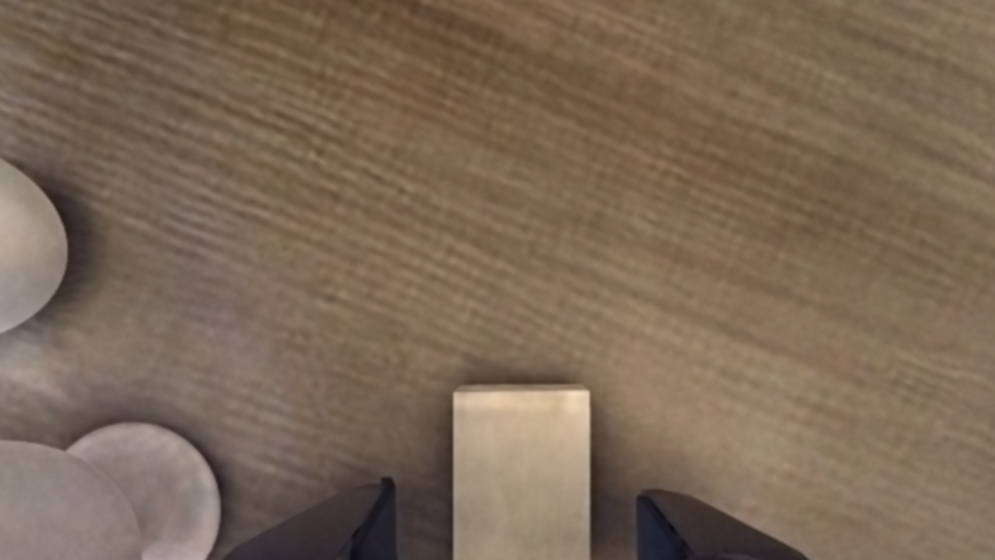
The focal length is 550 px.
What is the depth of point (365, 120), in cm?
13.3
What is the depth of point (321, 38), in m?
0.133
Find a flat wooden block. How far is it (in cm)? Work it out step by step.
Location: (515, 512)
Edge pixels: (453, 494), (589, 494)
Span in the image = 589 - 453 = 136 px
Physical span ≈ 2.9 cm
Distance from the camera = focal length × physical span / span in the image = 550 × 2.9 / 136 = 11.7 cm
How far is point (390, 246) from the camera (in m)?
0.133
